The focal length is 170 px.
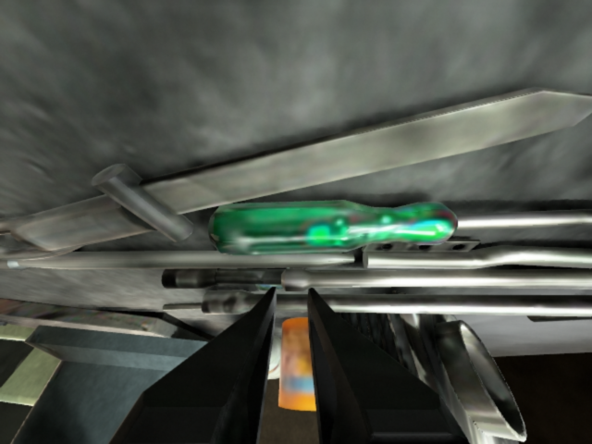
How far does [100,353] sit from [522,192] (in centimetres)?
33.9

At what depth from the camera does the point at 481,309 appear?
0.10 metres

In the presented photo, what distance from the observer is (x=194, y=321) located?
223 mm

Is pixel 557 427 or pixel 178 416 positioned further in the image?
pixel 557 427

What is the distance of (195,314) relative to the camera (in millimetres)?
197

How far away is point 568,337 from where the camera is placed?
0.25 meters

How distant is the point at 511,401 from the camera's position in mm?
108

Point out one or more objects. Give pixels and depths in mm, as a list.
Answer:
- grey handled file (489, 119): 41 mm
- cranked lever (529, 253): 80 mm
- steel rod (465, 278): 85 mm
- green handled screwdriver (274, 233): 56 mm

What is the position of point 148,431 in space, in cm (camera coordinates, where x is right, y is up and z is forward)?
(-2.6, -3.6, 3.0)

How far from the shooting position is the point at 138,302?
0.525ft

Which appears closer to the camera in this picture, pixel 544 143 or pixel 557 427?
pixel 544 143

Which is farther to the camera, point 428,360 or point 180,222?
point 428,360

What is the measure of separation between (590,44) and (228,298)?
0.17 meters

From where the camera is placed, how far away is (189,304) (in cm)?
15.7

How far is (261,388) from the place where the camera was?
0.07 meters

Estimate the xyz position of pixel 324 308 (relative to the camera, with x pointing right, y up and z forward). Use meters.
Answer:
(0.013, -0.039, 0.078)

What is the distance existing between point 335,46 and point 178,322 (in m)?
0.28

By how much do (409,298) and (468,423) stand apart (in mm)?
62
